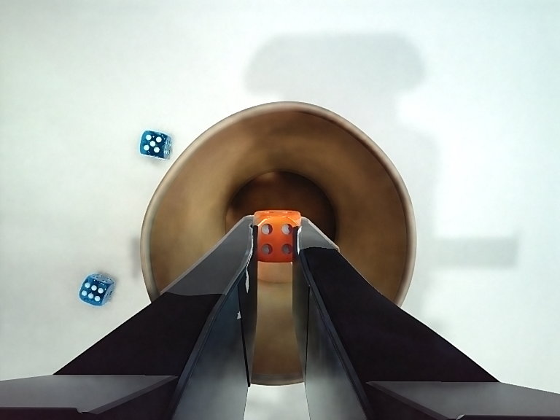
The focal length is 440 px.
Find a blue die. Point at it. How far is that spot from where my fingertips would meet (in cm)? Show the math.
Where the fingertips would meet: at (277, 231), depth ≈ 11.2 cm
Blue die: at (100, 287), depth ≈ 20.1 cm
Forward = object depth - fingertip depth = 20.1 - 11.2 = 8.9 cm
Right of the fingertips ≈ -8.2 cm
Down from the fingertips ≈ 3.0 cm
Total distance = sqrt(forward^2 + right^2 + down^2) = sqrt(8.9^2 + (-8.2)^2 + 3.0^2) = 12.5 cm
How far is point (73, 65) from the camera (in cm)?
21.2
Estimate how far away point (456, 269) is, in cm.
21.2
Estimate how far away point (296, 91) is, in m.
0.211
